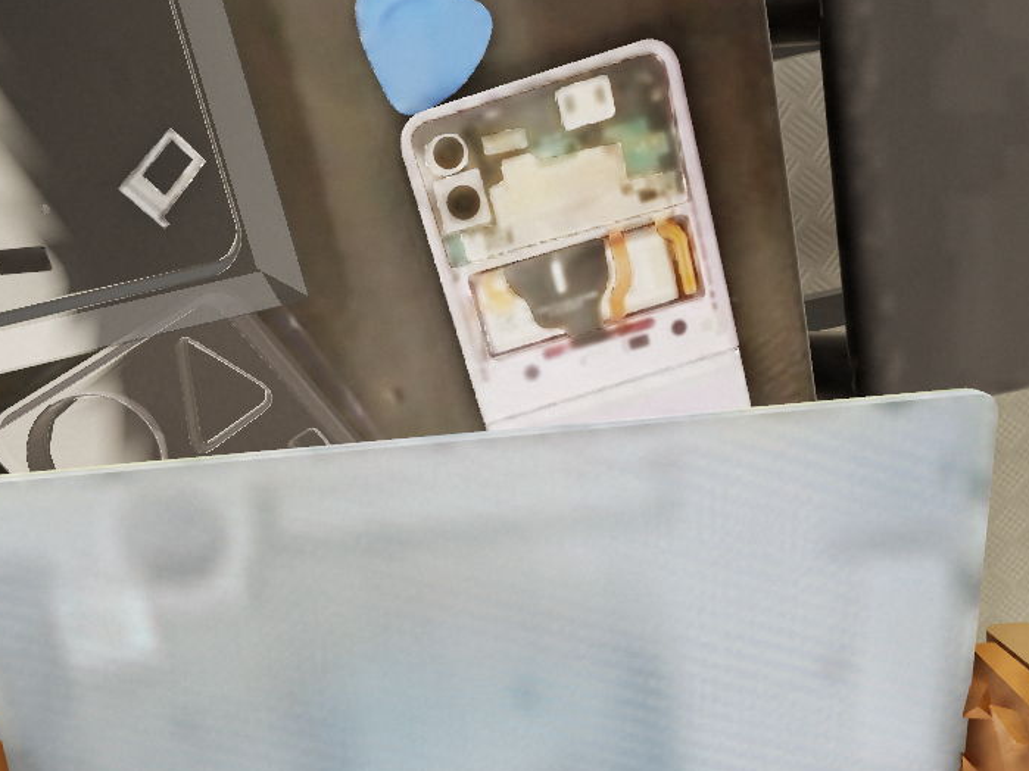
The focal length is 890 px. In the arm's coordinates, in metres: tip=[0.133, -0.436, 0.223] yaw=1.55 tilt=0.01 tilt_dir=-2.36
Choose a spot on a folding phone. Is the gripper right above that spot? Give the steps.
Folding phone: at (573, 159)
Where the gripper would land: (454, 342)
Error right in the picture: about 0.034 m
Error up in the picture: about 0.046 m
Picture right, in the arm's axes = (cos(yaw), sin(yaw)) = (cos(1.55), sin(1.55)) = (0.021, 1.000)
Picture up, in the arm's axes = (-sin(yaw), cos(yaw)) = (-1.000, 0.021)
Move = error right * picture right + error up * picture up = 0.034 * (0.021, 1.000) + 0.046 * (-1.000, 0.021) = (-0.045, 0.035) m
Goal = tip + move = (0.133, -0.436) + (-0.045, 0.035) = (0.088, -0.401) m
Length of the move = sqrt((-0.045)^2 + 0.035^2) = 0.057 m
Lined up (within 0.02 m)? 0.057 >= 0.02, so no
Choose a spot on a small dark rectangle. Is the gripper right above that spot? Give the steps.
Small dark rectangle: at (9, 259)
Where the gripper would land: (454, 342)
Error right in the picture: about -0.116 m
Error up in the picture: about 0.029 m
Picture right, in the arm's axes = (cos(yaw), sin(yaw)) = (cos(1.55), sin(1.55)) = (0.021, 1.000)
Picture up, in the arm's axes = (-sin(yaw), cos(yaw)) = (-1.000, 0.021)
Move = error right * picture right + error up * picture up = -0.116 * (0.021, 1.000) + 0.029 * (-1.000, 0.021) = (-0.031, -0.115) m
Goal = tip + move = (0.133, -0.436) + (-0.031, -0.115) = (0.102, -0.551) m
Length of the move = sqrt((-0.031)^2 + (-0.115)^2) = 0.119 m
Lined up (within 0.02 m)? 0.119 >= 0.02, so no
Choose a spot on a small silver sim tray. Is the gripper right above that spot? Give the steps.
Small silver sim tray: at (152, 202)
Where the gripper would land: (454, 342)
Error right in the picture: about -0.076 m
Error up in the picture: about 0.041 m
Picture right, in the arm's axes = (cos(yaw), sin(yaw)) = (cos(1.55), sin(1.55)) = (0.021, 1.000)
Picture up, in the arm's axes = (-sin(yaw), cos(yaw)) = (-1.000, 0.021)
Move = error right * picture right + error up * picture up = -0.076 * (0.021, 1.000) + 0.041 * (-1.000, 0.021) = (-0.043, -0.075) m
Goal = tip + move = (0.133, -0.436) + (-0.043, -0.075) = (0.090, -0.511) m
Length of the move = sqrt((-0.043)^2 + (-0.075)^2) = 0.086 m
Lined up (within 0.02 m)? 0.086 >= 0.02, so no
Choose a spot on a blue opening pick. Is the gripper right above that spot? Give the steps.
Blue opening pick: at (429, 66)
Where the gripper would land: (454, 342)
Error right in the picture: about -0.001 m
Error up in the picture: about 0.070 m
Picture right, in the arm's axes = (cos(yaw), sin(yaw)) = (cos(1.55), sin(1.55)) = (0.021, 1.000)
Picture up, in the arm's axes = (-sin(yaw), cos(yaw)) = (-1.000, 0.021)
Move = error right * picture right + error up * picture up = -0.001 * (0.021, 1.000) + 0.070 * (-1.000, 0.021) = (-0.070, 0.000) m
Goal = tip + move = (0.133, -0.436) + (-0.070, 0.000) = (0.063, -0.436) m
Length of the move = sqrt((-0.070)^2 + 0.000^2) = 0.070 m
Lined up (within 0.02 m)? 0.070 >= 0.02, so no
